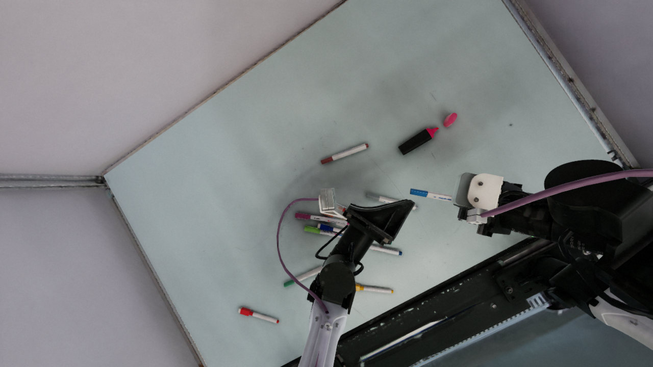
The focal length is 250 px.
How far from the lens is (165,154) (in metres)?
0.687

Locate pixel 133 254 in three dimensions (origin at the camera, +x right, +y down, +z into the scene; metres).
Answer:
(-0.579, 0.212, 0.742)

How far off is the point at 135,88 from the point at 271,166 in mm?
332

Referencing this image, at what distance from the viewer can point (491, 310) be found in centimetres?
57.0

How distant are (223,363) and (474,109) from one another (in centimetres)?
91.4

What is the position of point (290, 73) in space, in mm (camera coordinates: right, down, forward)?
(-94, -282, 635)

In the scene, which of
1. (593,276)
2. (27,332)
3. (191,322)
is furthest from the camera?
(191,322)

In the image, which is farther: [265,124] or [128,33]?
[265,124]

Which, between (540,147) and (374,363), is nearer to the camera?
(540,147)

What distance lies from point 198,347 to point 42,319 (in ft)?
1.109

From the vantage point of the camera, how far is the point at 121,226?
75.6cm

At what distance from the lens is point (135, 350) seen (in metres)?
0.610

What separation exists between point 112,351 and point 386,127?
0.827 m

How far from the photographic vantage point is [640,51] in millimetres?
456

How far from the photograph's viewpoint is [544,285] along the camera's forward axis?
1.680ft

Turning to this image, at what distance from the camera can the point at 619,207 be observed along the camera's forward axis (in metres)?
0.218

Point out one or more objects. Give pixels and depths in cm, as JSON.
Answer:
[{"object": "black highlighter", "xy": [404, 149], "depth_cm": 58.6}]

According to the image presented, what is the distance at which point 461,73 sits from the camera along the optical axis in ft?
1.899
